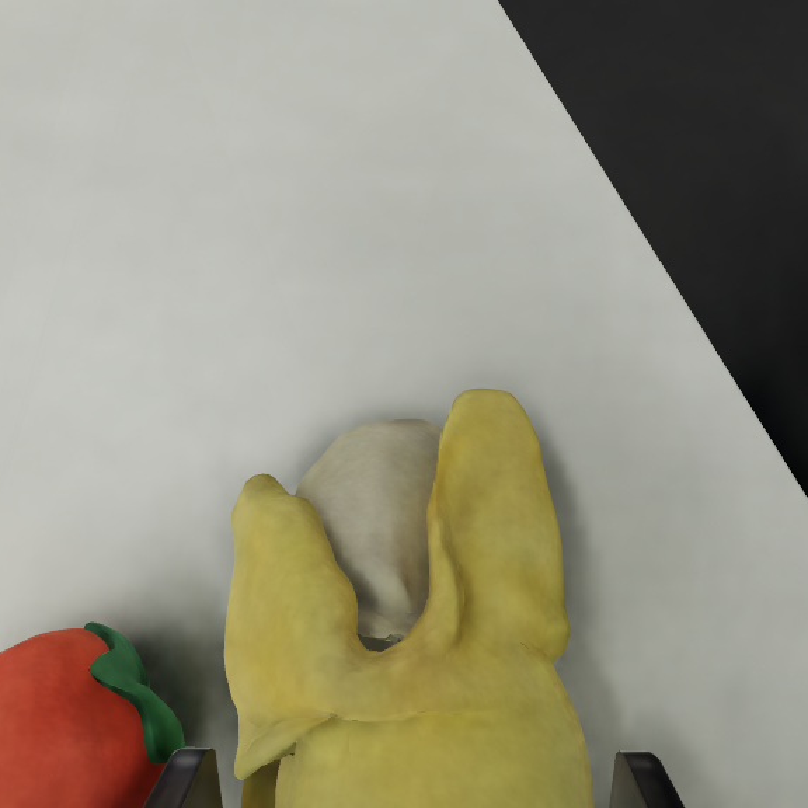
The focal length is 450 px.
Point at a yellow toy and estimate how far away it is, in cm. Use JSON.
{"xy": [342, 702], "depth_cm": 6.4}
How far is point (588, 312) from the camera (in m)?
0.142
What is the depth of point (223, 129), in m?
0.159
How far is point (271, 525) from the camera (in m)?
0.083
